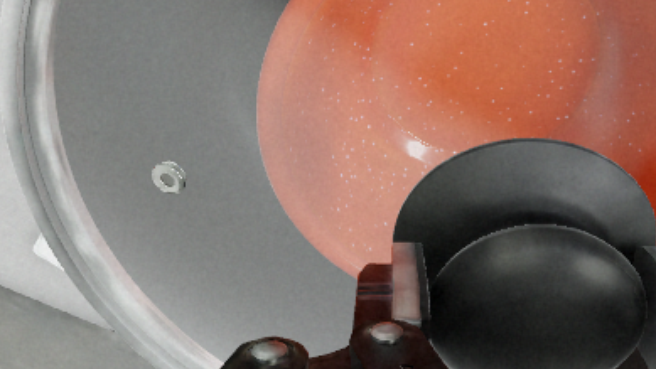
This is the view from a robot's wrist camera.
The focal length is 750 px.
(1) Which one is more distant from the lens: the surface at <486, 169> or the surface at <363, 354>?
Solution: surface at <486, 169>
(2) depth check: the surface at <22, 356> vs the surface at <157, 172>, which is farther
Solution: surface at <22, 356>
(3) What's the z-distance of the surface at <523, 233> from the camera, in m?
Solution: 0.141
(4) Please report the distance between the lens and the surface at <587, 258>. Measure in m.
Solution: 0.138
(5) What is the distance between the camera and the surface at <17, 128>, in m?
Solution: 0.184
(6) Estimate the true distance between the surface at <486, 169> and the surface at <523, 233>. Measure in m.
Solution: 0.019
